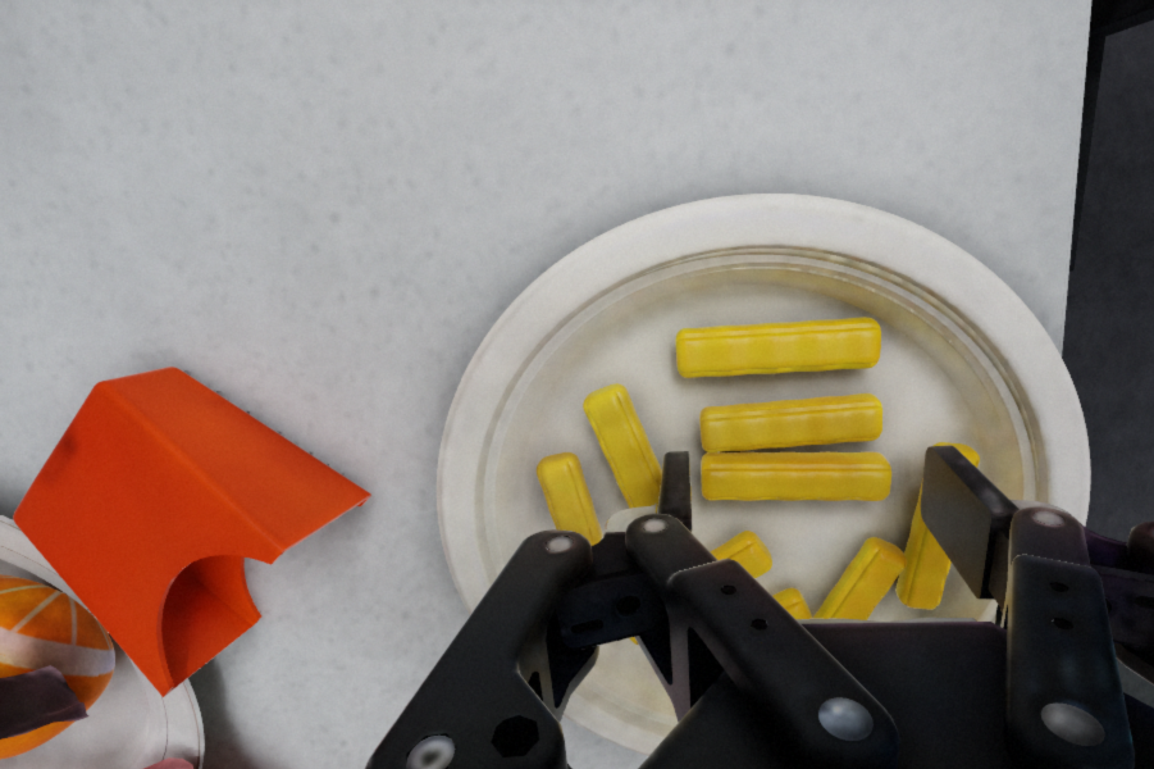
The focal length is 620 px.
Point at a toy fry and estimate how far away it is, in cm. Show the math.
Location: (785, 419)
Edge pixels: (700, 430), (882, 416)
Span in pixels = sqrt((882 - 700)^2 + (430 - 416)^2) = 183 px
Physical span ≈ 4.9 cm
Distance = focal length * physical span / span in pixels = 620 * 4.9 / 183 = 16.6 cm
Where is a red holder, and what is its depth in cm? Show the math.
Location: (119, 477)
Edge pixels: (84, 604), (253, 417)
Span in pixels = sqrt((253 - 84)^2 + (604 - 417)^2) = 252 px
Physical span ≈ 7.1 cm
Distance = focal length * physical span / span in pixels = 620 * 7.1 / 252 = 17.5 cm
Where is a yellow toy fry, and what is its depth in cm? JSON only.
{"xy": [638, 462], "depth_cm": 17.5}
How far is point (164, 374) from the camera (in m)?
0.178
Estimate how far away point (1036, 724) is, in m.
0.071
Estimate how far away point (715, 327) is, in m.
0.164
